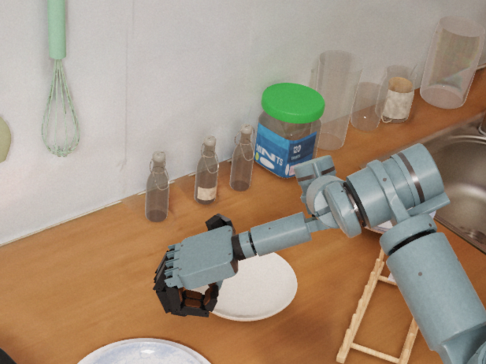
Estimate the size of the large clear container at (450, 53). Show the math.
Actual span ~ 24.4 cm
Opposite edges: (440, 107), (464, 17)
Apparent span = sqrt((464 - 440)**2 + (107 - 17)**2) = 93 px
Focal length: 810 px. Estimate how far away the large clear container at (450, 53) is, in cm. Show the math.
Depth = focal length * actual span / apparent span = 810 * 24.4 / 93 = 212.5 cm
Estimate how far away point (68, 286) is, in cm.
145.0
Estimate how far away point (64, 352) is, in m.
1.330
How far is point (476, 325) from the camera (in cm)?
95.0
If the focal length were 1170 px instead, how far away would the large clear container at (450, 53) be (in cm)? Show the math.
Depth = focal length * actual span / apparent span = 1170 * 24.4 / 93 = 307.0 cm
